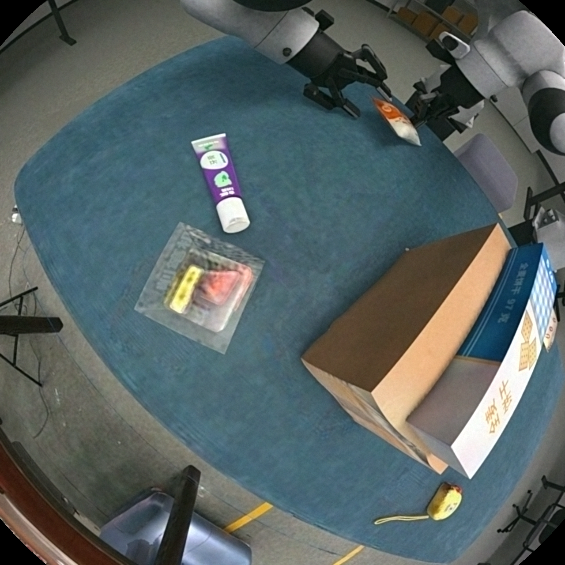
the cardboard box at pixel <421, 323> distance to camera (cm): 16
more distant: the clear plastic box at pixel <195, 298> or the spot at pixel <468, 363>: clear plastic box at pixel <195, 298>
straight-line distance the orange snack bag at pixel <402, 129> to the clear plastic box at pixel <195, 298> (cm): 40
